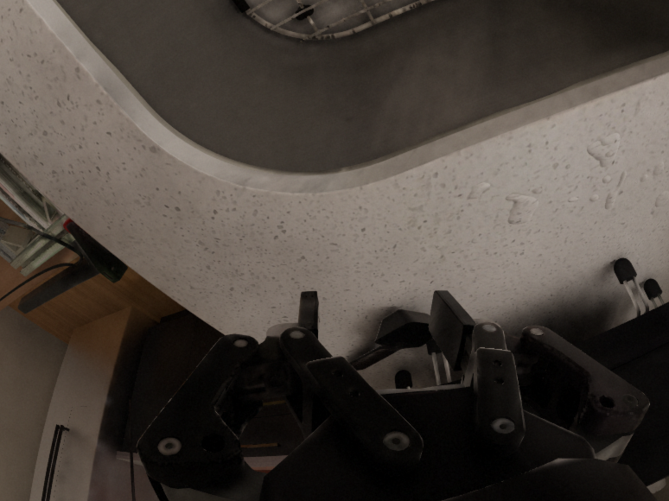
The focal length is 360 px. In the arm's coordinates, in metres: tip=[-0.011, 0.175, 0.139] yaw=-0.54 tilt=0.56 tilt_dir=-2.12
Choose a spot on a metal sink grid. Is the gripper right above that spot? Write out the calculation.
Metal sink grid: at (302, 10)
Going straight down, the gripper lands at: (361, 217)
Gap right in the picture ≈ -0.040 m
Gap up in the picture ≈ 0.075 m
Picture right, in the arm's axes = (cos(yaw), sin(yaw)) = (cos(-0.54), sin(-0.54)) = (0.858, -0.514)
Picture up, in the arm's axes = (-sin(yaw), cos(yaw)) = (0.514, 0.858)
Move = gap right × picture right + gap up × picture up = -0.040 × (0.858, -0.514) + 0.075 × (0.514, 0.858) = (0.004, 0.085) m
Target = tip + move = (-0.011, 0.175) + (0.004, 0.085) = (-0.007, 0.260) m
Distance to move = √(0.004² + 0.085²) = 0.085 m
Lined up (within 0.02 m)? 0.085 ≥ 0.02, so no
